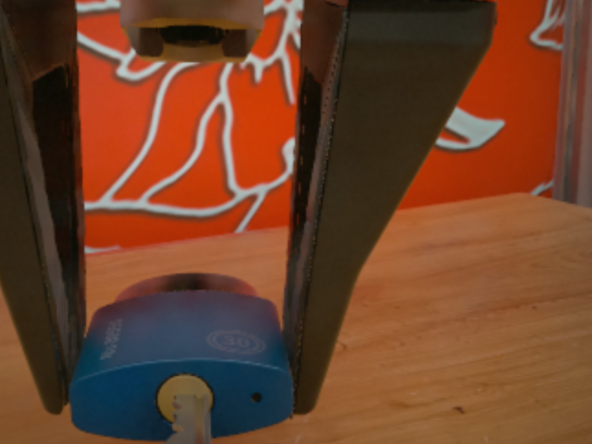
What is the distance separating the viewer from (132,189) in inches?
22.93

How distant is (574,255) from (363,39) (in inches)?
17.62

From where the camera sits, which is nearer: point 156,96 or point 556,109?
point 156,96

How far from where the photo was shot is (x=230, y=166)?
0.612 meters

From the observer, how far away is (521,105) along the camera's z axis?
0.727 metres

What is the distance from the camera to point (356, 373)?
1.234 feet

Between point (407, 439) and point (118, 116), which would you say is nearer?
point (407, 439)

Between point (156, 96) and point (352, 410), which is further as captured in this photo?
point (156, 96)

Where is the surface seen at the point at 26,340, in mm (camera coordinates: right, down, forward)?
(-44, 19, 147)

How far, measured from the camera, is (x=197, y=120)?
0.595 m

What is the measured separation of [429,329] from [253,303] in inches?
10.14

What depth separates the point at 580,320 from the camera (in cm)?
43.6

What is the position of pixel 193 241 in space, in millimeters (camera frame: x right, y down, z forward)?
(-66, 12, 583)

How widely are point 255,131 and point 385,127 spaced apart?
0.491 m

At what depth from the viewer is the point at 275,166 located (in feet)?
2.065

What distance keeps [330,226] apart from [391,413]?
0.214 m

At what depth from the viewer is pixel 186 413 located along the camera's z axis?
0.145 metres

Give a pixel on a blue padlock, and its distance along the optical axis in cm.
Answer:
(173,347), 15.5 cm
